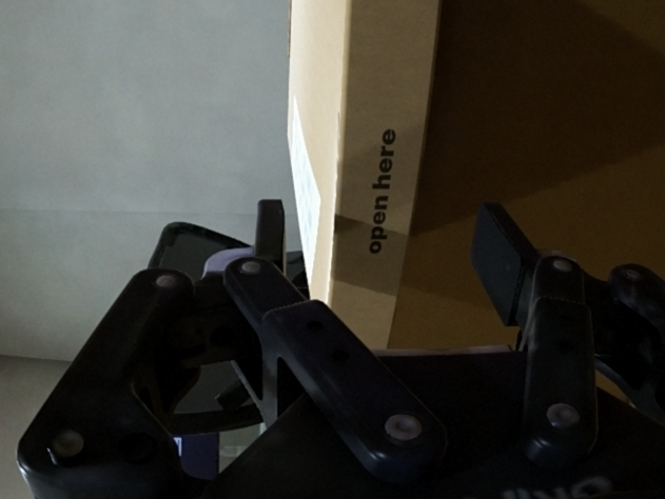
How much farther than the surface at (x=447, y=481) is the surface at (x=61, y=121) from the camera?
59.3 inches.
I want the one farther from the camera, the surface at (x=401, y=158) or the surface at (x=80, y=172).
The surface at (x=80, y=172).
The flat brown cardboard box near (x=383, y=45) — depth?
5.4 inches.
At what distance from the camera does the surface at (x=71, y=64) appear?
56.8 inches.
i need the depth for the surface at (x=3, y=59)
54.8 inches.
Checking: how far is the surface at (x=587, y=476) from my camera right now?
2.9 inches.
